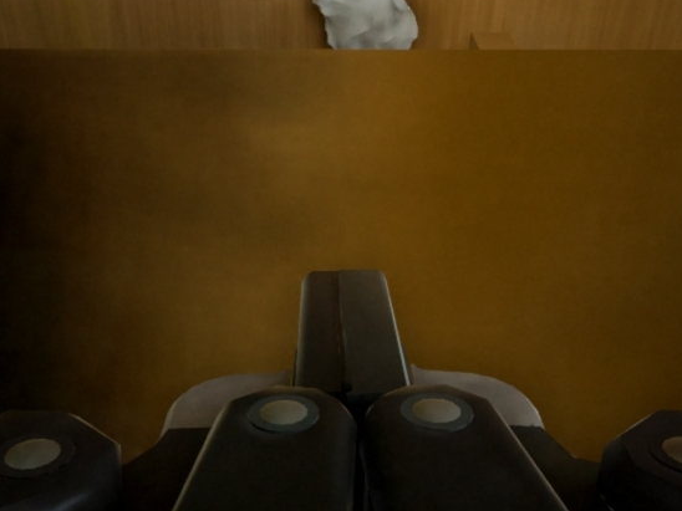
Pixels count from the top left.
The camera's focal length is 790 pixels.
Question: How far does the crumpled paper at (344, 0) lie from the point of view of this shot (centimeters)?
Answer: 85.0 centimeters

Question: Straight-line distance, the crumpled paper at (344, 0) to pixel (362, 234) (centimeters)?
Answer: 75.2 centimeters

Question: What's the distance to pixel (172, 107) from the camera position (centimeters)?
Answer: 19.3 centimeters

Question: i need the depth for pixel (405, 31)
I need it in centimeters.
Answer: 86.7 centimeters

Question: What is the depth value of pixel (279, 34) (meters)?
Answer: 0.906 meters

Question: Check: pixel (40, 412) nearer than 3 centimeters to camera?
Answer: No

